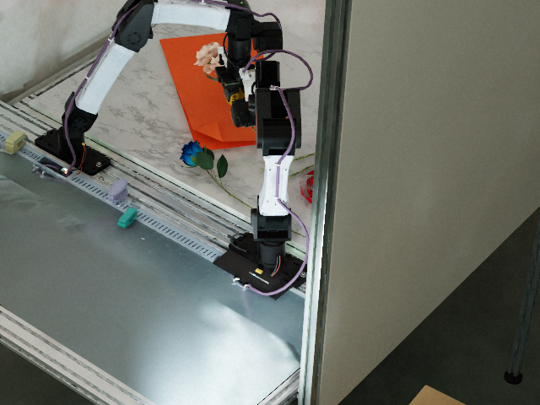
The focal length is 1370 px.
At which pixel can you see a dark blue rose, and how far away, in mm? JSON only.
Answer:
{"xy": [197, 159], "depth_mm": 3222}

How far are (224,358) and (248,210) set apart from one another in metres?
0.482

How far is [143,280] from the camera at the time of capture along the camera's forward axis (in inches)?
117.20

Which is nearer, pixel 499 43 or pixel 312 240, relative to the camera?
pixel 312 240

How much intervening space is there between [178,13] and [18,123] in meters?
0.568

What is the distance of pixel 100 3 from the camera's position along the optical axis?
368.5cm

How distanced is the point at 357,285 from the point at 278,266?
0.393 metres

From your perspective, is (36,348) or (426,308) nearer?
(36,348)

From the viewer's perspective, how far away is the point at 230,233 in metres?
3.113

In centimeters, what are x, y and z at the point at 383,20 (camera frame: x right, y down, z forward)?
(18.8, -30.2, 227.3)

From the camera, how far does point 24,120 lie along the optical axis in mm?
3426

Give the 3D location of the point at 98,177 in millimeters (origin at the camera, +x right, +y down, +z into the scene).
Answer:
(-409, -59, 3258)

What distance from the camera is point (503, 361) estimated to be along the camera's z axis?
12.902 ft

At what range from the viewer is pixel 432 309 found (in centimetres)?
304.6

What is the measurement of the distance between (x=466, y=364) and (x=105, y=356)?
1.447 m

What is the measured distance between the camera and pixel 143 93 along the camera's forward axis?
139.13 inches

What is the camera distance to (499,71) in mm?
2779

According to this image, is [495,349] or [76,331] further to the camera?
[495,349]
